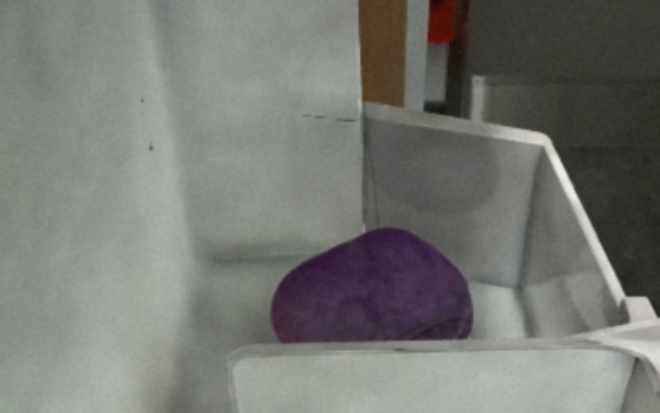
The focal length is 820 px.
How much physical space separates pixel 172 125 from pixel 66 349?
17.7 cm

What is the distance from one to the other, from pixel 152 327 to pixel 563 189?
17.6cm

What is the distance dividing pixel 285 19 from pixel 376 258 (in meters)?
0.12

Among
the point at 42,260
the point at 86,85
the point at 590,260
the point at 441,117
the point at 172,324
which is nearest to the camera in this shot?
the point at 42,260

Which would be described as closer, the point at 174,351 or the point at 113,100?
the point at 113,100

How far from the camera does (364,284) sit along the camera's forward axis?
339mm

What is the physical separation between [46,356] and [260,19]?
8.05 inches

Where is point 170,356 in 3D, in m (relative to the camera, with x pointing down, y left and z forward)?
(0.064, 0.068, 0.355)

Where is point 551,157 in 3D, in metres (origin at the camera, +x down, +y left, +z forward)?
(-0.022, -0.098, 0.361)

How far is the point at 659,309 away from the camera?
1.67 metres

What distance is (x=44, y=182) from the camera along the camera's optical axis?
0.689 feet

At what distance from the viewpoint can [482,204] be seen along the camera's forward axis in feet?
1.30

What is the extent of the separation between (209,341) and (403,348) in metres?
0.16

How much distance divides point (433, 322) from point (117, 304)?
13.3 centimetres

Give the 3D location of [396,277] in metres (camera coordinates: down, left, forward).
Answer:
(0.029, -0.028, 0.342)

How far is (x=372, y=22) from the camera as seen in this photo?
1381mm

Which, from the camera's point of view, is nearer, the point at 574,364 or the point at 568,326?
the point at 574,364

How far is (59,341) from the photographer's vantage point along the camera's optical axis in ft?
0.71

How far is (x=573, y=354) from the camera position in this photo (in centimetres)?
26.4

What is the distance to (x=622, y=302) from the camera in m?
0.28

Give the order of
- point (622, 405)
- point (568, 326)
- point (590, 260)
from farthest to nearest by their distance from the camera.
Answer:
point (568, 326)
point (590, 260)
point (622, 405)

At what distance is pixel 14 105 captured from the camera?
192mm

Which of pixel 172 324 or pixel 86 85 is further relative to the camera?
pixel 172 324
